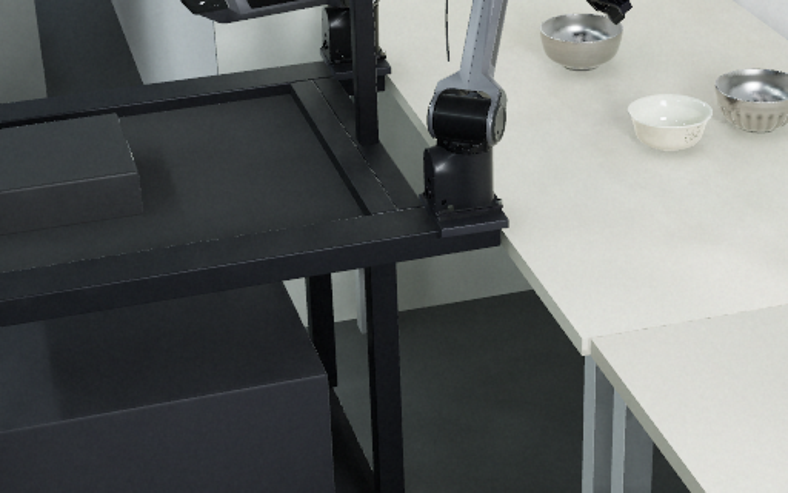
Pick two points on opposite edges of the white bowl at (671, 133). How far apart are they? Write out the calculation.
True span ≈ 10.9 cm
Edge pixels: (632, 122), (706, 122)
Span in pixels = 706 - 632 = 74 px
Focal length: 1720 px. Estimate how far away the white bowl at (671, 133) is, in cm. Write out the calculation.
Distance = focal length * true span / span in pixels = 1720 * 10.9 / 74 = 253.4 cm
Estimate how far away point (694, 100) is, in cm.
263.1
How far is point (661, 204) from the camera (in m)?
2.433
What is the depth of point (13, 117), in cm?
275.1
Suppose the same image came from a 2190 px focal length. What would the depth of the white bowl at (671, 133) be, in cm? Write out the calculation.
Distance = focal length * true span / span in pixels = 2190 * 10.9 / 74 = 322.6 cm
